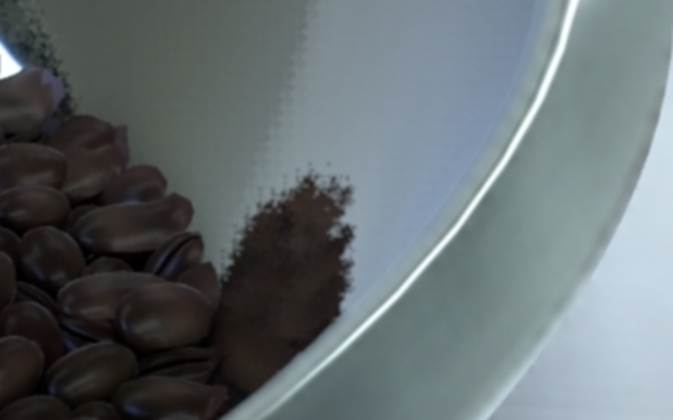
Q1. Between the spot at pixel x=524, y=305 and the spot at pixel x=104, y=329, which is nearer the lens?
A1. spot at pixel x=524, y=305

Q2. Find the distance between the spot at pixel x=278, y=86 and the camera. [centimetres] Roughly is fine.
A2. 17

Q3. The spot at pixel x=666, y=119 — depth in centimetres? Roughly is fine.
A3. 23

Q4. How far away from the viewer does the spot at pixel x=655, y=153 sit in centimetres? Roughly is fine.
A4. 22

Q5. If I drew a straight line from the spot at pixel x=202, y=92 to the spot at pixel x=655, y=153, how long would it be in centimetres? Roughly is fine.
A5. 7

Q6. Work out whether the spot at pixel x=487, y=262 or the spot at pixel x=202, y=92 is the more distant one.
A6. spot at pixel x=202, y=92

